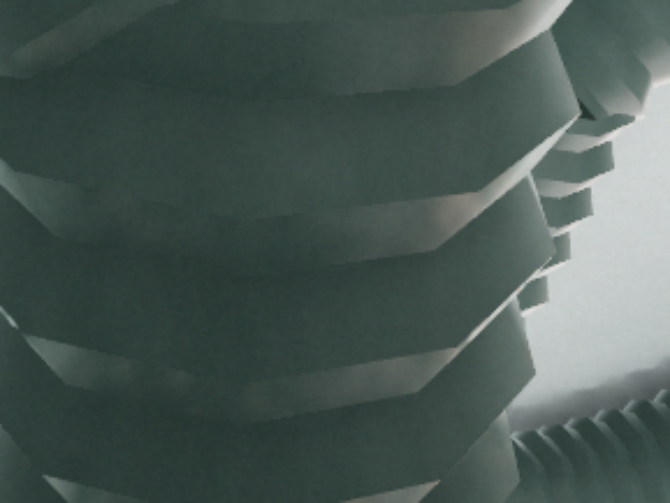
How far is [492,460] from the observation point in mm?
82

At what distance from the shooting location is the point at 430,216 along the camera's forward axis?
0.205 feet

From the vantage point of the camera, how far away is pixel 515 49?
6.5cm

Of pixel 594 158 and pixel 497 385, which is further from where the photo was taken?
pixel 594 158

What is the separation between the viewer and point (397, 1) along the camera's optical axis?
55mm

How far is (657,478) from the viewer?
1.002 ft

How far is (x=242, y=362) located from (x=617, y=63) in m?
0.148

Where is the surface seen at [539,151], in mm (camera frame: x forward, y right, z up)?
(68, 11, 5)

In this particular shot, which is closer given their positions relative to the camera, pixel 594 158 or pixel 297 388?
pixel 297 388

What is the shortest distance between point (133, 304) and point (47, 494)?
0.062ft

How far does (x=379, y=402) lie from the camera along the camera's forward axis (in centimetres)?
7.0

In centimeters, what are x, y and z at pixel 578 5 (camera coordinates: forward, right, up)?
(19.7, 3.7, 3.7)

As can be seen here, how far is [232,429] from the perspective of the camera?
0.221ft

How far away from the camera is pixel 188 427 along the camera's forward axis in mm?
68

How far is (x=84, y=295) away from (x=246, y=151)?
13mm

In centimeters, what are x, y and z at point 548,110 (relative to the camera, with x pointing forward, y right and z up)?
(6.7, 1.1, 0.7)

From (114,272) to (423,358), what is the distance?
16mm

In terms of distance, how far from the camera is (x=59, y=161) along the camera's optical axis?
60 millimetres

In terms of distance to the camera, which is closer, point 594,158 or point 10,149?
point 10,149

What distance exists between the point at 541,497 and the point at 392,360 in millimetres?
242

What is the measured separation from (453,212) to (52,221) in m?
0.019
